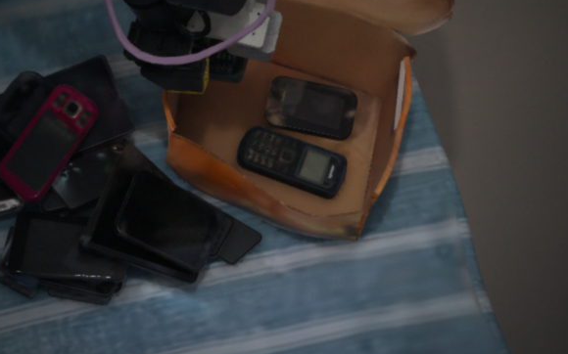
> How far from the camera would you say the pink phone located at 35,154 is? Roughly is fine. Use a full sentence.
The z-distance from the camera to the pink phone located at 35,154 is 2.2 m.
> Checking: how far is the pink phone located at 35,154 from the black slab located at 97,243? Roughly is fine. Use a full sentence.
The distance from the pink phone located at 35,154 to the black slab located at 97,243 is 0.1 m.
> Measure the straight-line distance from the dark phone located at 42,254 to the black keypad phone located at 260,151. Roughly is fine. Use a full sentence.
The vector from the dark phone located at 42,254 to the black keypad phone located at 260,151 has a length of 0.2 m.
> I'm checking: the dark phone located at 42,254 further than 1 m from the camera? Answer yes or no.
yes
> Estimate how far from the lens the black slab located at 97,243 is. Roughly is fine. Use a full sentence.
The camera depth at the black slab located at 97,243 is 2.2 m.
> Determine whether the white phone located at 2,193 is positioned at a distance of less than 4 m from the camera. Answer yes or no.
yes
